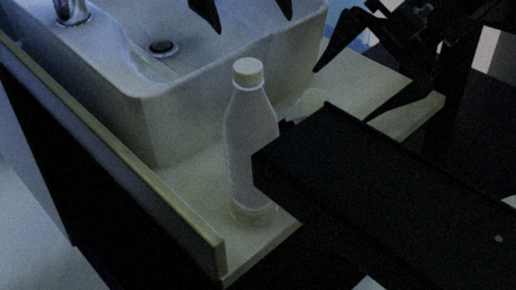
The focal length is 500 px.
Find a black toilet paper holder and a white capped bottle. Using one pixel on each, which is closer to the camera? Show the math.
Black toilet paper holder: pixel (319, 163), depth ≈ 34.5 cm
White capped bottle: pixel (252, 73), depth ≈ 47.7 cm
Compare the depths: 34.5 < 47.7
Closer to the camera: black toilet paper holder
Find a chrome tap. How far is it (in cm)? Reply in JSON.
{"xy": [69, 10], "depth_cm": 70.7}
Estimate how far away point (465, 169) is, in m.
1.174
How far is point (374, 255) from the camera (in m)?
0.297
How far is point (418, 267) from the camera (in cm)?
28.3
